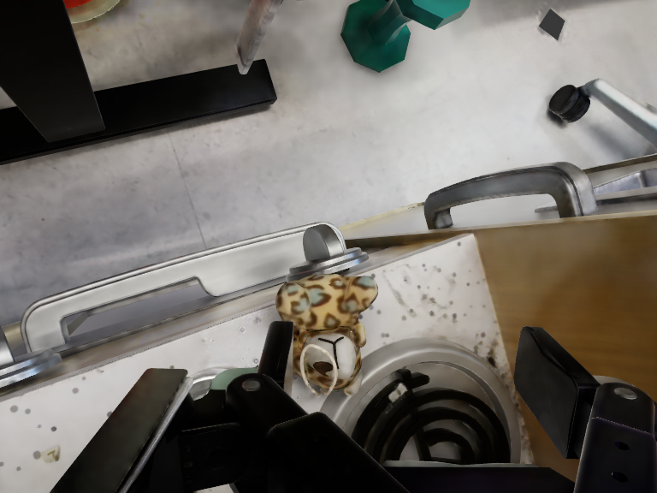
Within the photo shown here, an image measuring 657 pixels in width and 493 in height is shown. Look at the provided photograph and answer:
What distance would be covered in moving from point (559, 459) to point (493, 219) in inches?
6.83

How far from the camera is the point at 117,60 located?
76.7cm

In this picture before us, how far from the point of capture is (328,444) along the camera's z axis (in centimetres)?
8.8

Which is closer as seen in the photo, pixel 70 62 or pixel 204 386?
pixel 204 386

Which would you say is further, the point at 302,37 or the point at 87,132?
the point at 302,37

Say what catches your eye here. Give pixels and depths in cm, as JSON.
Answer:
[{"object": "toy leopard", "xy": [323, 307], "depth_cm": 24.0}, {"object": "oven knob", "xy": [329, 250], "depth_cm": 30.8}, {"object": "chair", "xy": [567, 96], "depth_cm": 100.6}]

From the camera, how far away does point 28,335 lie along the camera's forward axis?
1.105ft

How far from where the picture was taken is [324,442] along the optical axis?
9.1 cm

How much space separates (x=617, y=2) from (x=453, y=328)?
1169 mm

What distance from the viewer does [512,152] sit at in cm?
101.8

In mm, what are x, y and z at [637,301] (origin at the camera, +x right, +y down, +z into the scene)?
(133, 24, 215)

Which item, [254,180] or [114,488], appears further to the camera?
[254,180]

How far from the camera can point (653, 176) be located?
1.246 ft

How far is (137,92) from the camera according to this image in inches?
29.16

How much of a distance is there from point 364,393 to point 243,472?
0.159m

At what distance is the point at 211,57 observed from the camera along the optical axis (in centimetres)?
81.5

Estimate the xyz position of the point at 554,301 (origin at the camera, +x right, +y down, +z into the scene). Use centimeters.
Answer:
(11.8, 2.9, 26.0)

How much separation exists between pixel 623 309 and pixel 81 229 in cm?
72.4
